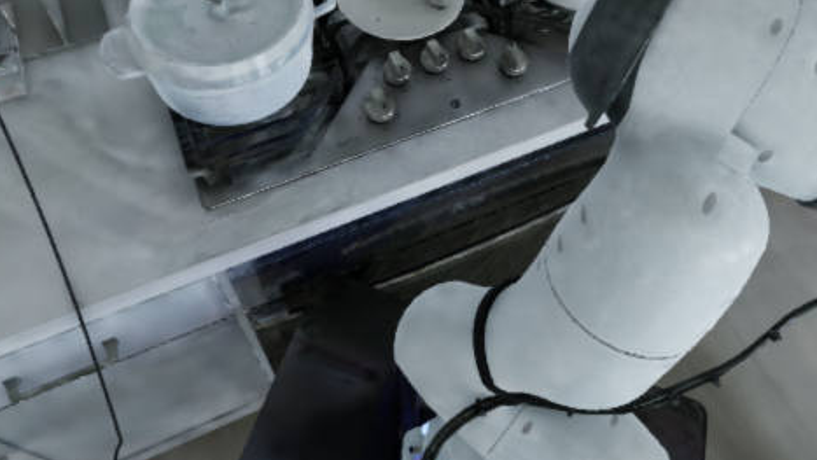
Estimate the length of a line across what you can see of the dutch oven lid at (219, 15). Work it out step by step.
Actual size ≈ 23.3 cm
Edges: (124, 26), (312, 6)
Apparent size = √((312 − 124)² + (26 − 6)²) = 189 px
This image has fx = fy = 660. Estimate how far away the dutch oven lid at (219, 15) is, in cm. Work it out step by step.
Distance from the camera = focal length × actual size / apparent size = 660 × 23.3 / 189 = 81.4 cm
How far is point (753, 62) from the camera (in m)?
0.357
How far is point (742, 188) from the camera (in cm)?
35.8
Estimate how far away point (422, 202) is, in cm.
99.0
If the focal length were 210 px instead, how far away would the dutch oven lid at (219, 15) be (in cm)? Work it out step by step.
Distance from the camera = focal length × actual size / apparent size = 210 × 23.3 / 189 = 25.9 cm
